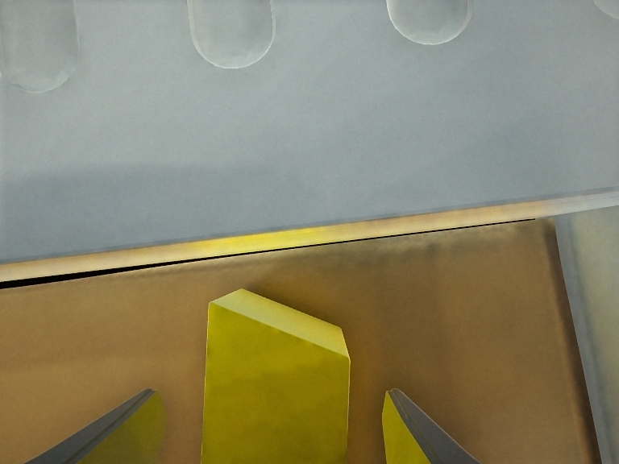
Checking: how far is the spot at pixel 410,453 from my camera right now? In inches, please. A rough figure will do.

It's 3 inches away.

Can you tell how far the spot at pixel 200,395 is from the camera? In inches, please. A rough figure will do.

Close to 5 inches.

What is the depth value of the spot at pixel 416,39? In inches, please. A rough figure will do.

2 inches or so.

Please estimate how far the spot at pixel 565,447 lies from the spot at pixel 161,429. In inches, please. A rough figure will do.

Close to 4 inches.

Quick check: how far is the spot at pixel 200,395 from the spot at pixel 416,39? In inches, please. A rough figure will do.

Close to 5 inches.

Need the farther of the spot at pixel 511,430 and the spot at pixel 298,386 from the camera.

Probably the spot at pixel 511,430.

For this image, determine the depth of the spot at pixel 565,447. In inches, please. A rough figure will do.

5 inches, roughly.

